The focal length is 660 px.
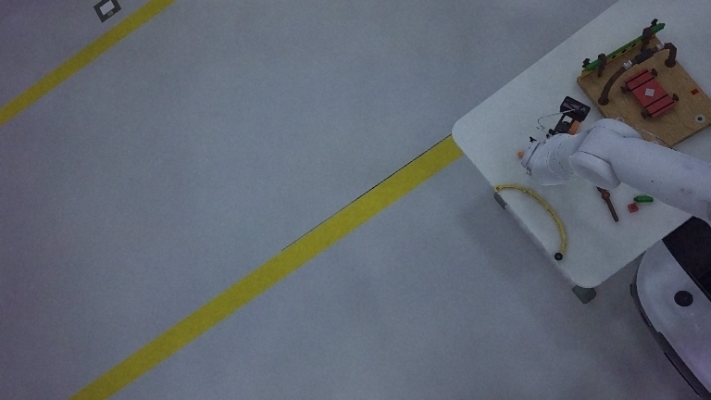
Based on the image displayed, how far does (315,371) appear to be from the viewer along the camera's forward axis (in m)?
2.478

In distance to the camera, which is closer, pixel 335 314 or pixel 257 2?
pixel 335 314

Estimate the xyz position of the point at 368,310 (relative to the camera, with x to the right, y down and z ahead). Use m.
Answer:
(0.051, 0.420, 2.494)

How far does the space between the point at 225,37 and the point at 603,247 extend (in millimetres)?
2048

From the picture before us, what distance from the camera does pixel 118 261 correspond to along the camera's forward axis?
2.850 m

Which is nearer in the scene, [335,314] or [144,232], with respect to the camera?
[335,314]

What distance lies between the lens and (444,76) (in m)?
2.703

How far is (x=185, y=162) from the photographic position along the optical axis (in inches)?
114.59

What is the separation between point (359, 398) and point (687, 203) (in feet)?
5.164

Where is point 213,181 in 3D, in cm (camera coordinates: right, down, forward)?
(-61.5, -8.2, 284.4)

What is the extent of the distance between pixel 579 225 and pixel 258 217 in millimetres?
1416

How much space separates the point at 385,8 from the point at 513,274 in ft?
4.224

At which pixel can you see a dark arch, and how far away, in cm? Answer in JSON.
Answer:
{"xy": [626, 66], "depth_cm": 163.8}

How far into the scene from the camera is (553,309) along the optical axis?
2.321m

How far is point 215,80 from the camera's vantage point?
9.848 feet

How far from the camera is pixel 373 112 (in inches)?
107.86

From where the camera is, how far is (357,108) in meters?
2.764

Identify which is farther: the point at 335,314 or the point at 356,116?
the point at 356,116
